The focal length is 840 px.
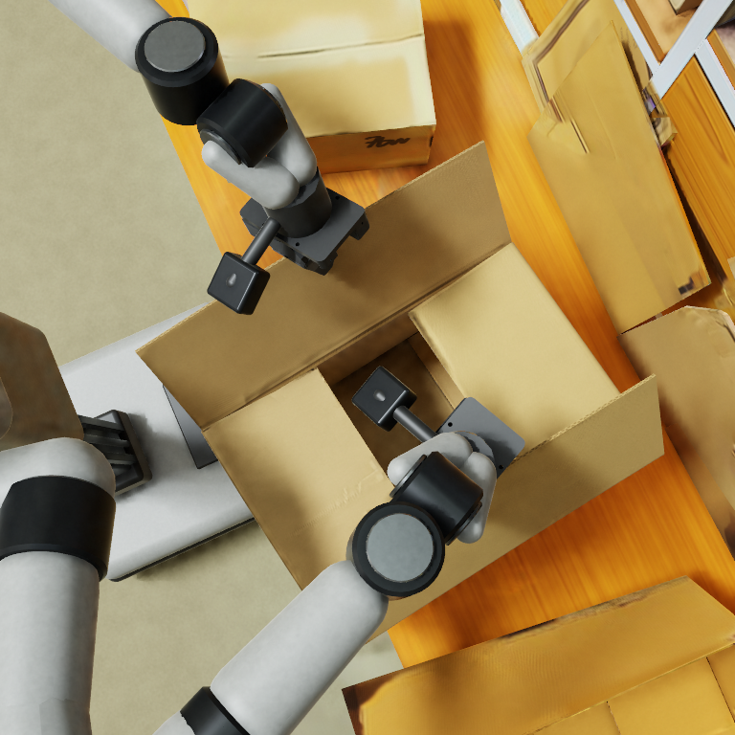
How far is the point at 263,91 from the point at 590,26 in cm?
59.9

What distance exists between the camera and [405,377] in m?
1.19

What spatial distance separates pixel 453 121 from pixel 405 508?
0.82m

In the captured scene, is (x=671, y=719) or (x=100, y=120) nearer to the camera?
(x=671, y=719)

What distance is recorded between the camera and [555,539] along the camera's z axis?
1.17 meters

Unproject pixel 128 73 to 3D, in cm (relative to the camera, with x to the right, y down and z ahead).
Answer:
(-60.2, -74.2, 212.6)

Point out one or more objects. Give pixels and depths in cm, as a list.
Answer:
- brown cardboard sheet [599, 187]: 109.9 cm

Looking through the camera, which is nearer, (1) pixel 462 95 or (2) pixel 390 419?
(2) pixel 390 419

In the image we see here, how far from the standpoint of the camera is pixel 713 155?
878 millimetres

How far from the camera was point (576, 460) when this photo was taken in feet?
2.75

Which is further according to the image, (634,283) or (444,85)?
(444,85)

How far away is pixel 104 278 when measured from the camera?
205.7cm

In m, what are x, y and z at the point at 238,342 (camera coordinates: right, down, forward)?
(-0.132, -0.026, 0.863)

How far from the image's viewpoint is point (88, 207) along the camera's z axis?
81.91 inches

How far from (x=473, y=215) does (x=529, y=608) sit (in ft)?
1.85

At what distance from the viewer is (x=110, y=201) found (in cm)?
208.2

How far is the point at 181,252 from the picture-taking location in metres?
2.06

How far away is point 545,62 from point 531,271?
42.0 cm
